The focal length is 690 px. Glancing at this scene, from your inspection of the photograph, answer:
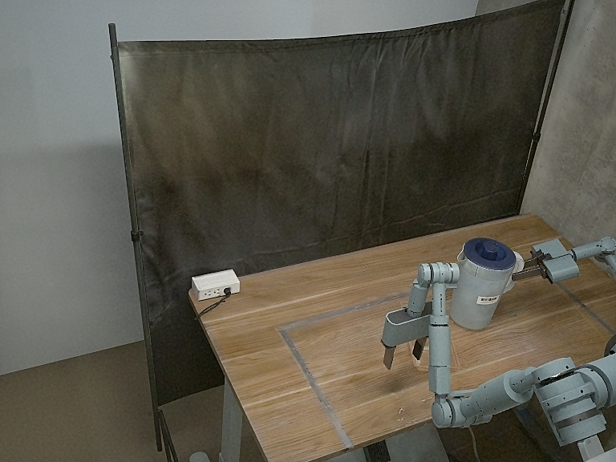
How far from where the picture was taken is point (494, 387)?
59.94 inches

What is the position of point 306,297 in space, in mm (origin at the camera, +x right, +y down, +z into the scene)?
(-4, 220, 2256)

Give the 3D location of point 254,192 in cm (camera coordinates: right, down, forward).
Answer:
(-16.4, -12.0, 211.5)

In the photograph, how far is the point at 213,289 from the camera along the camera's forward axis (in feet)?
7.161

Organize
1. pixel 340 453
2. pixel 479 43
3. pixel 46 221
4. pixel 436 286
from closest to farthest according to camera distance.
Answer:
pixel 436 286
pixel 340 453
pixel 479 43
pixel 46 221

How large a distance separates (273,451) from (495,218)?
58.13 inches

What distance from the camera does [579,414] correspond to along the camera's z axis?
131.9 centimetres

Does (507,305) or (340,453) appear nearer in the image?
(340,453)

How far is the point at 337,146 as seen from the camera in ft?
7.158

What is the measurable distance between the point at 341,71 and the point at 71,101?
39.12 inches

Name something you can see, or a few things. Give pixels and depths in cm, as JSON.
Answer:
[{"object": "pitcher", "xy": [489, 289], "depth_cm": 207.6}, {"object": "white power outlet box", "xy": [203, 290], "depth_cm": 216.8}]

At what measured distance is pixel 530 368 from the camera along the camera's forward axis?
4.772ft

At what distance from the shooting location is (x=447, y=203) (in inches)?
102.54

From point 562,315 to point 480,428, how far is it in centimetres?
89.6

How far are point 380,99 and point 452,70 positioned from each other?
0.262 metres

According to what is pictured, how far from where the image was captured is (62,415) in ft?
9.274

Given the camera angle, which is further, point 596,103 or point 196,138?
point 596,103

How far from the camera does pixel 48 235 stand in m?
2.665
